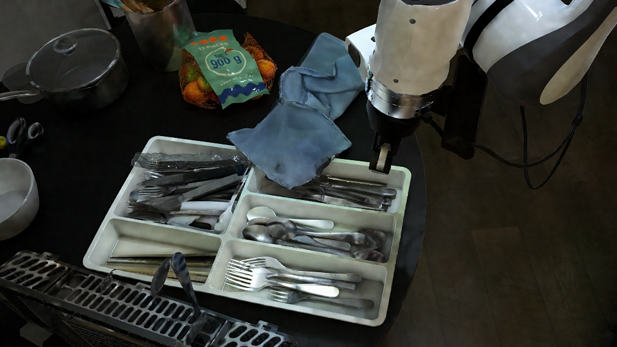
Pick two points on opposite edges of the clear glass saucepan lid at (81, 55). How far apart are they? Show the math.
True size ≈ 19.9 cm
Edges: (29, 82), (117, 38)
Size in pixels = sqrt((117 - 29)^2 + (82 - 38)^2) = 98 px
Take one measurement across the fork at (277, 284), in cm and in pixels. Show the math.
True size ≈ 17.7 cm
Edges: (229, 276), (337, 294)
Size in pixels = sqrt((337 - 229)^2 + (294 - 276)^2) = 109 px
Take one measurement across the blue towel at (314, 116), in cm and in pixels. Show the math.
True size ≈ 17.6 cm
Edges: (279, 84), (348, 147)
Size in pixels = sqrt((348 - 279)^2 + (147 - 84)^2) = 93 px
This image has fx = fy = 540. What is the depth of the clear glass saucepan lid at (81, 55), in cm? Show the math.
Depth = focal length * true size / size in pixels = 540 * 19.9 / 98 = 109.7 cm
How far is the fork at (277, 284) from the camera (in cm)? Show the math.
Depth = focal length * true size / size in pixels = 540 * 17.7 / 109 = 87.7 cm
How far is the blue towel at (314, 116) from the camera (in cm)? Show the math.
Depth = focal length * true size / size in pixels = 540 * 17.6 / 93 = 102.2 cm
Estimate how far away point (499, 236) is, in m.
1.700
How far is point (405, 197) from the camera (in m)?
0.898
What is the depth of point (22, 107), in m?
1.212
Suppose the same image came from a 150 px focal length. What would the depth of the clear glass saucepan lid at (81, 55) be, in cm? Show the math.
Depth = focal length * true size / size in pixels = 150 * 19.9 / 98 = 30.5 cm
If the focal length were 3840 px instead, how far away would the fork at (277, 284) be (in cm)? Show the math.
Depth = focal length * true size / size in pixels = 3840 * 17.7 / 109 = 623.6 cm
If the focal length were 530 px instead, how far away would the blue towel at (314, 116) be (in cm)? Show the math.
Depth = focal length * true size / size in pixels = 530 * 17.6 / 93 = 100.3 cm
